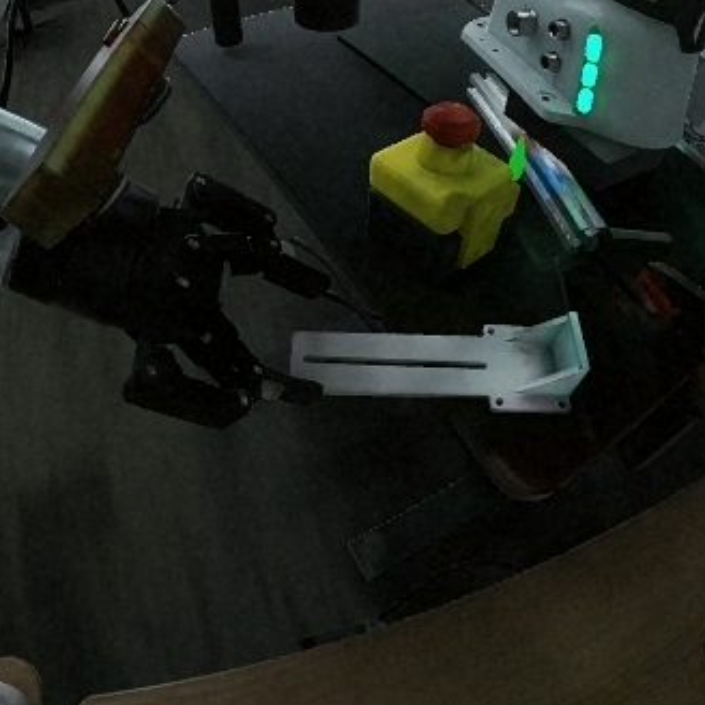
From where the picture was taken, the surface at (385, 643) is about 42.2 centimetres away.
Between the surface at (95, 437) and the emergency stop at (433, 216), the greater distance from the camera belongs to the surface at (95, 437).
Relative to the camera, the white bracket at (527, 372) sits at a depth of 32.7 centimetres.
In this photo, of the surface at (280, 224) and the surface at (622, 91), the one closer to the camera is the surface at (622, 91).
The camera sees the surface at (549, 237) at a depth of 39.7 centimetres.
